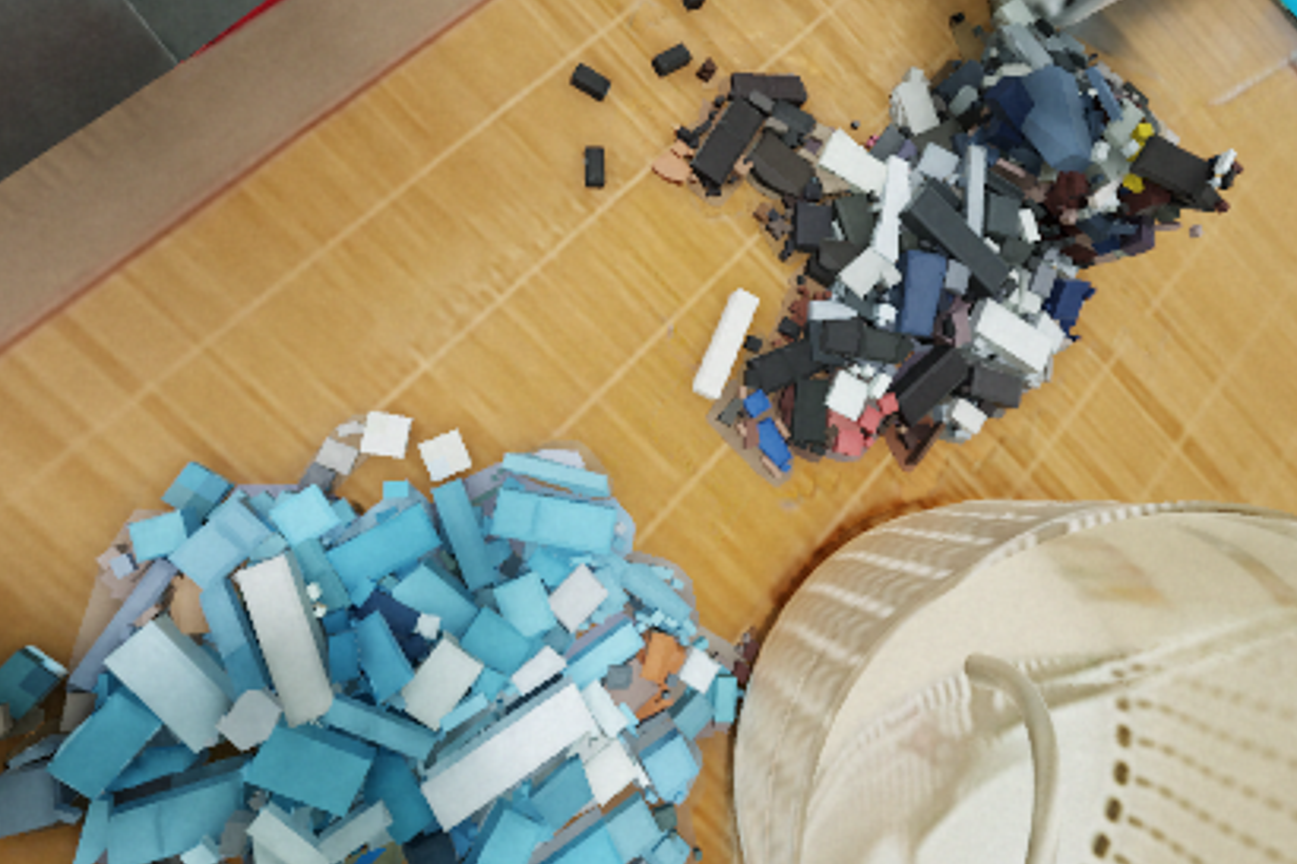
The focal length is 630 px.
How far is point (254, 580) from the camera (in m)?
0.204
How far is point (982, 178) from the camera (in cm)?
28.9
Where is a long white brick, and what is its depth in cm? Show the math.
Pixel: (735, 308)
Endpoints: (704, 395), (746, 294)
Apparent span = sqrt((746 - 704)**2 + (395 - 294)**2) = 109 px
Actual span ~ 4.9 cm
Distance = focal length * actual span / apparent span = 630 * 4.9 / 109 = 28.3 cm
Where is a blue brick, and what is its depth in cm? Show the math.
Pixel: (324, 776)
Endpoints: (262, 746), (360, 783)
Apparent span = sqrt((360 - 262)**2 + (783 - 746)**2) = 105 px
Actual span ~ 3.2 cm
Distance = focal length * actual span / apparent span = 630 * 3.2 / 105 = 19.2 cm
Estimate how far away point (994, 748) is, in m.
0.284
